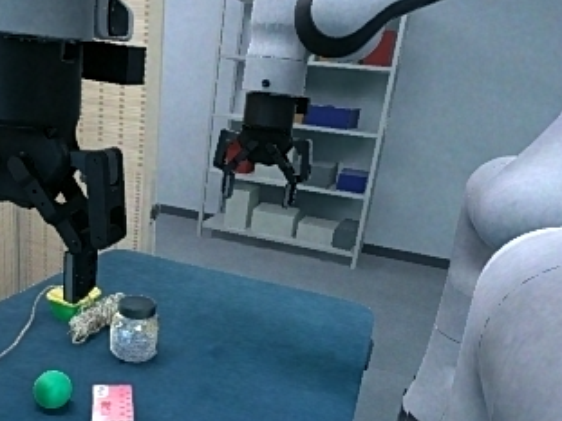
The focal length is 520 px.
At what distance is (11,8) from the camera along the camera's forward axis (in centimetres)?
25.4

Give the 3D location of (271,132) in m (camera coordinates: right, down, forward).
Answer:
(-0.018, -0.111, 0.786)

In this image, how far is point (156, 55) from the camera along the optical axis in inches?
51.16

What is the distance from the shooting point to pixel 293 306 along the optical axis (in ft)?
3.898

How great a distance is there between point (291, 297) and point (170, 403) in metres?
0.534

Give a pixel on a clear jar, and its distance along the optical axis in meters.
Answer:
(132,344), 0.809 meters

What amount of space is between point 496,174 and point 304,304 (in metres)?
0.604

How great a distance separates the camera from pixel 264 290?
49.50 inches

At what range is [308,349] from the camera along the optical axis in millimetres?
994

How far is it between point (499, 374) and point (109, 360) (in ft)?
2.378

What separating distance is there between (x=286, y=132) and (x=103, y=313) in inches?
18.62

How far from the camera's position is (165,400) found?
29.60 inches

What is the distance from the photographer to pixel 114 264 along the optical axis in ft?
4.151

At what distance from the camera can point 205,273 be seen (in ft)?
4.272

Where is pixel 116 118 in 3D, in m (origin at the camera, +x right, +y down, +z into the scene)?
(-0.440, -0.244, 1.363)
